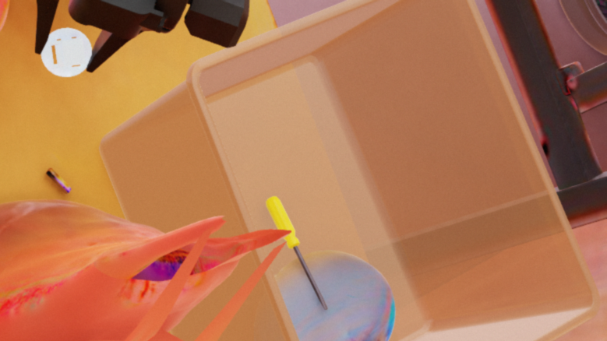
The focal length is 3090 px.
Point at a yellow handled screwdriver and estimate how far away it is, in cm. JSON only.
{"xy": [271, 202], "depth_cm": 233.2}
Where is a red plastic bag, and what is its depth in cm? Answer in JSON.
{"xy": [40, 333], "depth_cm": 199.0}
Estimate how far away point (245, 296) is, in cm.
195.1
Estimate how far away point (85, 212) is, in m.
2.155
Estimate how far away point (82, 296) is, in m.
1.947
